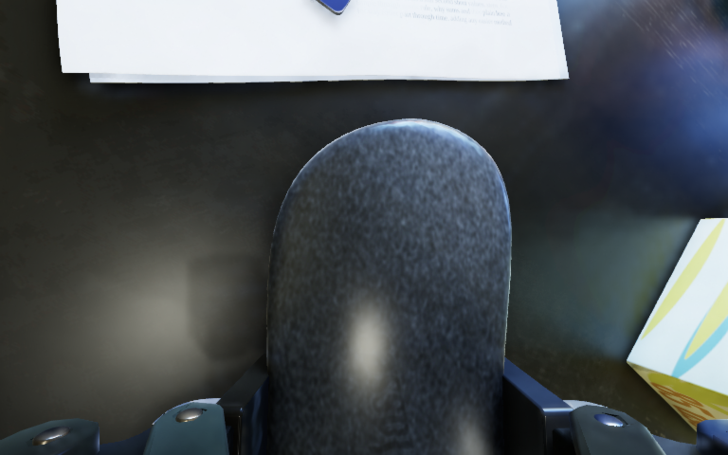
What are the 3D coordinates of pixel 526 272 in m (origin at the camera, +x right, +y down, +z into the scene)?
(0.085, 0.023, 0.161)

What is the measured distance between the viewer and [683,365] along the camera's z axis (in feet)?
0.509

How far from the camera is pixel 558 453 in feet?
0.201

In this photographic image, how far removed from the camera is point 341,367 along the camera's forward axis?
0.079 metres

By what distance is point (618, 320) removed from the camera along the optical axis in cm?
17.8

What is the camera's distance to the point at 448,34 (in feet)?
0.497

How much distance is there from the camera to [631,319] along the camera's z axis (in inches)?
7.12

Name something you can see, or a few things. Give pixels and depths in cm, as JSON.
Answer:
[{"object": "glasses case", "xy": [353, 331], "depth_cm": 8.0}]

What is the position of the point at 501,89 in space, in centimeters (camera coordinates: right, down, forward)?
(7.2, -7.2, 16.2)

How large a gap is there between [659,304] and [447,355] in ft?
0.603

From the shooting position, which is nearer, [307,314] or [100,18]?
[307,314]

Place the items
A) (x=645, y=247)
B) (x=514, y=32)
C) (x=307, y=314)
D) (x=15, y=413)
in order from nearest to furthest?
(x=307, y=314) < (x=15, y=413) < (x=514, y=32) < (x=645, y=247)

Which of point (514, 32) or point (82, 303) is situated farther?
point (514, 32)

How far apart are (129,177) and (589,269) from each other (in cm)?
22.4

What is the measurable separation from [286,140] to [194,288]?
0.226ft

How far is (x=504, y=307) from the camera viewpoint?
86mm

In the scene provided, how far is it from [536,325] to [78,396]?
19.7 cm

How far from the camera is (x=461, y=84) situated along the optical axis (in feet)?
0.509
